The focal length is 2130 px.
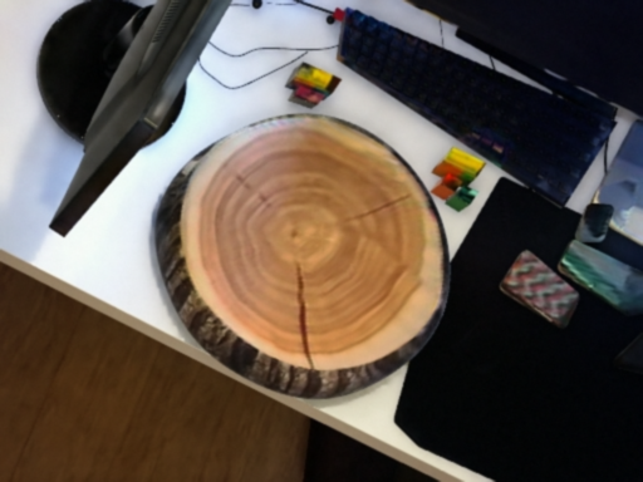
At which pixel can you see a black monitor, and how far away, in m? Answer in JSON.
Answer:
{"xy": [121, 73], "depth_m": 2.392}

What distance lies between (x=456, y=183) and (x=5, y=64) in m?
0.608

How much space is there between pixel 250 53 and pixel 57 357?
76.0 centimetres

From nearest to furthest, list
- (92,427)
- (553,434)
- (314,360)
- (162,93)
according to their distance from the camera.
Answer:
1. (162,93)
2. (314,360)
3. (553,434)
4. (92,427)

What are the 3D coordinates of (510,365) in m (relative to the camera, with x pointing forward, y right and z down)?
(2.774, 0.246, 0.162)

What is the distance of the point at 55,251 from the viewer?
2.561 meters

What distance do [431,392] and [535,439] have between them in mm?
157

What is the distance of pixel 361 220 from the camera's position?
2.670 metres

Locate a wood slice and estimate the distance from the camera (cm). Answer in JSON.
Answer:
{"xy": [298, 261], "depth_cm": 261.3}

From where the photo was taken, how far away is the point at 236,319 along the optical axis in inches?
100.62

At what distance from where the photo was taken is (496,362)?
108.92 inches

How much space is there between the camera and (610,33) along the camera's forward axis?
2807mm

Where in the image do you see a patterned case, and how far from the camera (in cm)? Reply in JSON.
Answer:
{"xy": [528, 281], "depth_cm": 280.9}

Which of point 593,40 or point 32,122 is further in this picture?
point 593,40

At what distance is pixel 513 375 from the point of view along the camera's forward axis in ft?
9.088

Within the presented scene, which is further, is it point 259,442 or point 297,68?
point 259,442

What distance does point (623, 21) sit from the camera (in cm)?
277.8

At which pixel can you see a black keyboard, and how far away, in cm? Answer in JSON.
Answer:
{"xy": [426, 75], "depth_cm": 284.9}

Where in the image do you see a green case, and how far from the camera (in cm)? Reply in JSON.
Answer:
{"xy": [580, 265], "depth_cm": 285.9}

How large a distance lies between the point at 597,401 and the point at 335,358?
0.419 meters

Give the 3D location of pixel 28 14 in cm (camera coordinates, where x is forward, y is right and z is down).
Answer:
(265.4, -36.5, -28.2)

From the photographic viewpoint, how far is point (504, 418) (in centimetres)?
274.2
